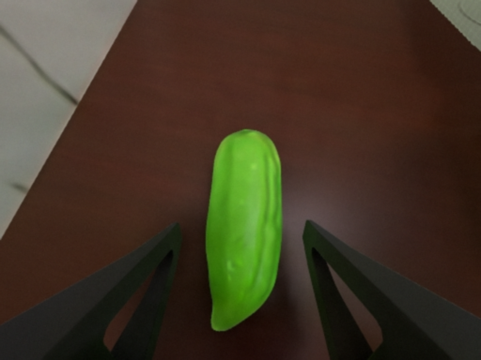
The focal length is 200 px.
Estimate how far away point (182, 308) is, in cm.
13.7
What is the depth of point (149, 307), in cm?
8.7
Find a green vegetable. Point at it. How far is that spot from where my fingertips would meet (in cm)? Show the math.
Where the fingertips would meet: pixel (242, 229), depth ~ 11.4 cm
Green vegetable: pixel (245, 266), depth ~ 10.2 cm
Ahead = object depth - fingertip depth = 10.2 - 11.4 = -1.2 cm
Right of the fingertips ~ 0.2 cm
Down from the fingertips ~ 1.7 cm
Distance = sqrt(ahead**2 + right**2 + down**2) = sqrt((-1.2)**2 + 0.2**2 + 1.7**2) = 2.1 cm
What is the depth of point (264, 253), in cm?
10.4
